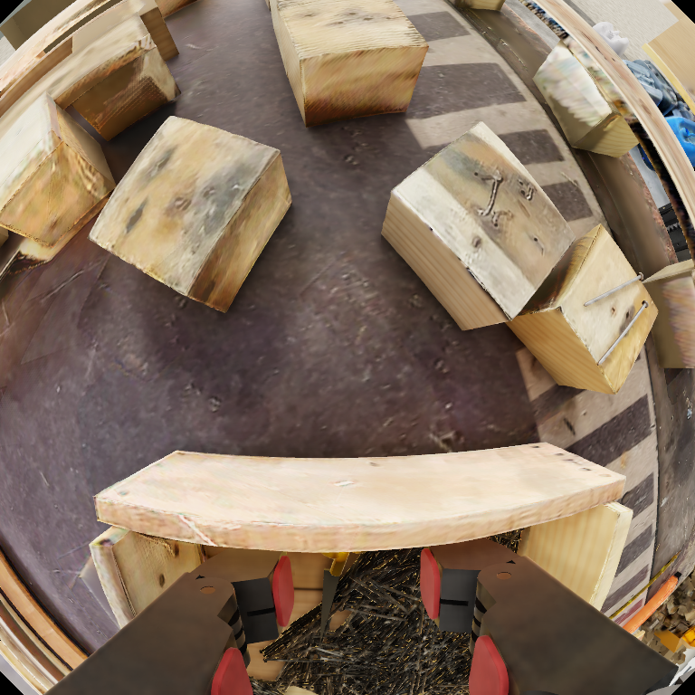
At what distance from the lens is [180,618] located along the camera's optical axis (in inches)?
2.87

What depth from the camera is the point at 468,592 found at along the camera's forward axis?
0.106 meters

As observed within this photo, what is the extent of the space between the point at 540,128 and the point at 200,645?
42.0 cm

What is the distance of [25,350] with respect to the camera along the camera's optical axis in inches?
8.14

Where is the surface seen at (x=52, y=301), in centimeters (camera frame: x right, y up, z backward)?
(-26.7, 4.1, -21.0)

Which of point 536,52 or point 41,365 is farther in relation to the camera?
point 536,52

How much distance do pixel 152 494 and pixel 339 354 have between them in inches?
5.65

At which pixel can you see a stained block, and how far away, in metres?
[223, 209], 0.153 metres

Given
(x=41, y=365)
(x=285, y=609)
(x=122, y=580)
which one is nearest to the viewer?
(x=122, y=580)

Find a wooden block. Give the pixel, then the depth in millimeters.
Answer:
[459, 199], 154 millimeters

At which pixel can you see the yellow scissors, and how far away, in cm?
(328,596), 17.9 cm

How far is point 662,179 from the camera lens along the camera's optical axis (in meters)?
0.160

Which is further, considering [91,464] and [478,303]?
[91,464]

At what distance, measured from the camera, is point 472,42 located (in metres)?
0.235

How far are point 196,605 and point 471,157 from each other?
0.247 metres

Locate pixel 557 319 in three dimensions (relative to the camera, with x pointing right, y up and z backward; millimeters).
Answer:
(120, 16, -159)

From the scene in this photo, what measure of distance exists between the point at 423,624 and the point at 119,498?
22.9 cm

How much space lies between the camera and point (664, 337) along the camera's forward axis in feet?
0.703

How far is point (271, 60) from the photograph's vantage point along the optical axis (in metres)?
0.227

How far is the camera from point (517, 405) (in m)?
0.222
